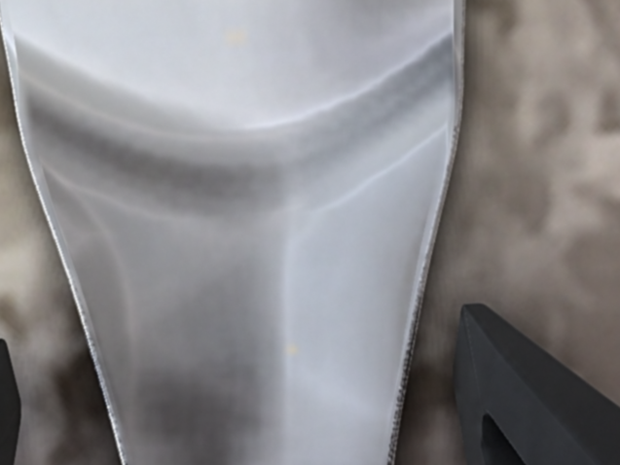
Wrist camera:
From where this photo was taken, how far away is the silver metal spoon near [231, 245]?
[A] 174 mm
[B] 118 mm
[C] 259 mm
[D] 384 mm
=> [B]
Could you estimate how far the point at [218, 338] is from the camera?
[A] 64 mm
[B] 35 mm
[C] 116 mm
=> [C]
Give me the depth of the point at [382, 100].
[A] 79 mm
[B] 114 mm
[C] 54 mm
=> [B]
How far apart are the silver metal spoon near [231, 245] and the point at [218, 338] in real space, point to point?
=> 13 mm
